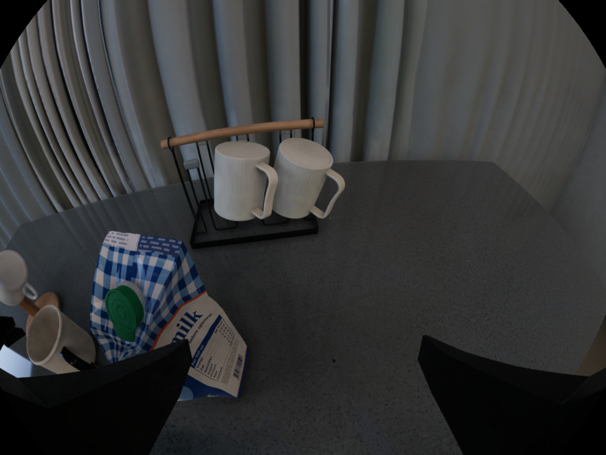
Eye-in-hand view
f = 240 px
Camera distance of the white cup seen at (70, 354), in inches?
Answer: Depth: 6.2 inches.
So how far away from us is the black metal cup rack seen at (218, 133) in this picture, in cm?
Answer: 31.1 centimeters from the camera.
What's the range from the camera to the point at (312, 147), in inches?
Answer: 13.2 inches, roughly.
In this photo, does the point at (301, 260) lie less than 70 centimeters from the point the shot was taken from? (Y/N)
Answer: Y.
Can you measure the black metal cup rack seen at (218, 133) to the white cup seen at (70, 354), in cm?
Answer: Roughly 37.0 centimeters in a straight line.
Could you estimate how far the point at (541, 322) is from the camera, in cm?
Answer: Approximately 24.0 centimeters.
